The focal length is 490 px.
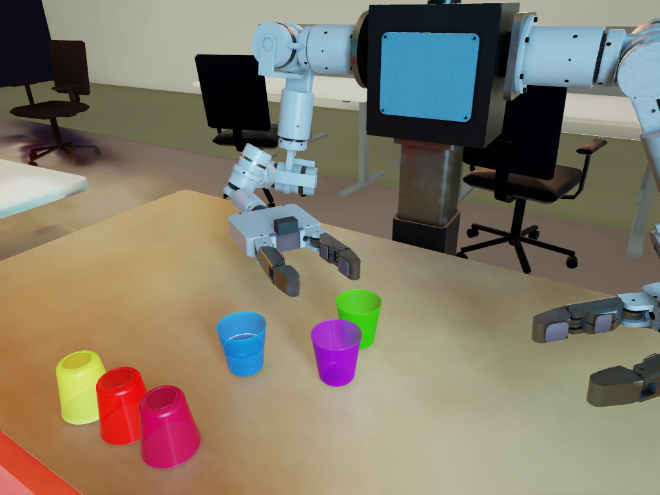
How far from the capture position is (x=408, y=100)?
43.05 inches

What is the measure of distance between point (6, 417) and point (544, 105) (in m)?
2.052

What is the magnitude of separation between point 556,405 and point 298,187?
92.4 cm

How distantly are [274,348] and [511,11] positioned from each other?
2.701 ft

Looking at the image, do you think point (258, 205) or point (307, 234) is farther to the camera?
point (258, 205)

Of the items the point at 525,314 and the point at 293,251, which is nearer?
the point at 525,314

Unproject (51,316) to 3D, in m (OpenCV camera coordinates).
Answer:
(-0.539, 0.134, 0.951)

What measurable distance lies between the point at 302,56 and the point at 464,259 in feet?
2.090

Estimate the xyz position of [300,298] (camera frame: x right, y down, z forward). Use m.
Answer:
(-0.061, 0.103, 0.999)

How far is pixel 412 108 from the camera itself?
1097 millimetres

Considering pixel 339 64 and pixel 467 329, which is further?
pixel 339 64

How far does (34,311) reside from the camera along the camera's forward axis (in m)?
0.968

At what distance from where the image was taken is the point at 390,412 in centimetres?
71.7

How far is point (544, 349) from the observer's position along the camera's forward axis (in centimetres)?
84.1

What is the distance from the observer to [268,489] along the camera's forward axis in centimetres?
60.6

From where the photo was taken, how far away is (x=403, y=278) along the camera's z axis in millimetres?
1063

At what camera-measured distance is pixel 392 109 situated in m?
1.121
